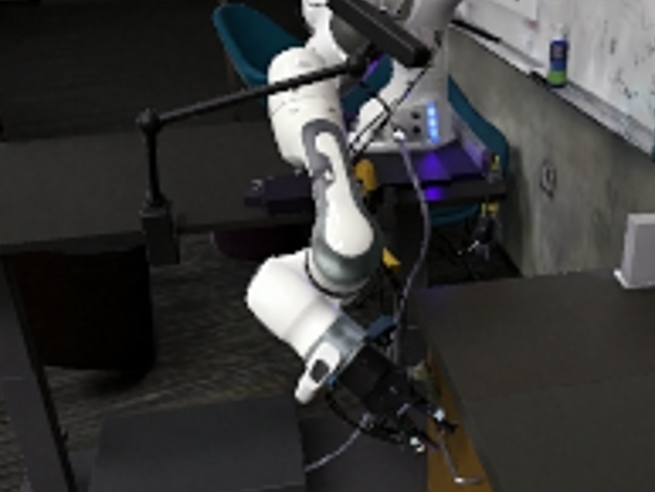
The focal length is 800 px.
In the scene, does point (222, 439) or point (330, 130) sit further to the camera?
point (222, 439)

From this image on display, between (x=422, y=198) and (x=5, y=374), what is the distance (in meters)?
0.985

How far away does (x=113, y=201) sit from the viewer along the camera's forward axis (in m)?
1.511

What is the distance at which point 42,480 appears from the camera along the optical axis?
74.19 inches

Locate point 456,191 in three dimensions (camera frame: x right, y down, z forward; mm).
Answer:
(235, -99, 1449)

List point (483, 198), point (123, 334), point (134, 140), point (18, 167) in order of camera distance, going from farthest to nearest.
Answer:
1. point (123, 334)
2. point (134, 140)
3. point (18, 167)
4. point (483, 198)

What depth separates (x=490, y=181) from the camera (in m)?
1.438

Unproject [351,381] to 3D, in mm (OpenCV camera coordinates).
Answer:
(33, 188, 1107)

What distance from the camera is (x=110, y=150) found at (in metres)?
1.789

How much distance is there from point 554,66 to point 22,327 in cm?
163.2

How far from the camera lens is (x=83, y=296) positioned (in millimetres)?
2537

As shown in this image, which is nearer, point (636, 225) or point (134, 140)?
point (636, 225)

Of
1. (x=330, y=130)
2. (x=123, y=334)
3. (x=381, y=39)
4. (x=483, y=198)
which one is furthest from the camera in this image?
(x=123, y=334)

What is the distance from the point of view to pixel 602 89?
218.5cm

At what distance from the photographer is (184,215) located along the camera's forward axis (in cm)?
143.0

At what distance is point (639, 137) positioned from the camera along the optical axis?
1.957m

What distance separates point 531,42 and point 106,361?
1748 mm

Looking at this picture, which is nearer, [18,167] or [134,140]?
[18,167]

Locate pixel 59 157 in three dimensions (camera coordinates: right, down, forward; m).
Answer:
(-0.563, -0.186, 1.767)

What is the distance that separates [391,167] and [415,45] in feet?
1.641

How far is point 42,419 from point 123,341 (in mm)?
778

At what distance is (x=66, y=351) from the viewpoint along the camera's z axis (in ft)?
8.667

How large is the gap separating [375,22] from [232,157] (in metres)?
0.693
